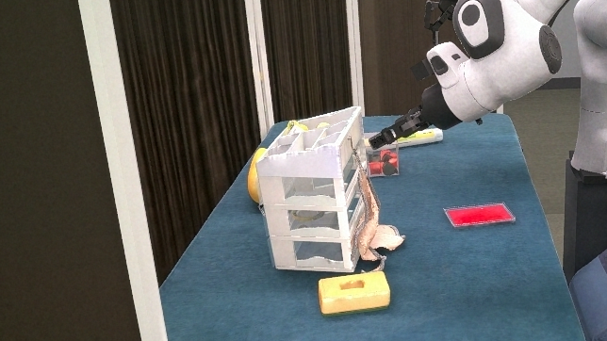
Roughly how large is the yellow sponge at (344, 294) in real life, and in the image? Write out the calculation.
Real size ≈ 11.2 cm
Opposite edges: (319, 298), (389, 289)
Size in the image = sqrt((389 - 319)^2 + (298 - 289)^2) = 71 px
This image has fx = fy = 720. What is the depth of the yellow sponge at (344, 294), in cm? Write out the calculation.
Distance = focal length * real size / size in the image = 720 * 11.2 / 71 = 113.6 cm
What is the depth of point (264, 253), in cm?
135.7
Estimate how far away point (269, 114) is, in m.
2.184
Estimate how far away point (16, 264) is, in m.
0.805
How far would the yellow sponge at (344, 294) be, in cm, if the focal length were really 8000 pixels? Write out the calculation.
Distance = focal length * real size / size in the image = 8000 * 11.2 / 71 = 1262.0 cm
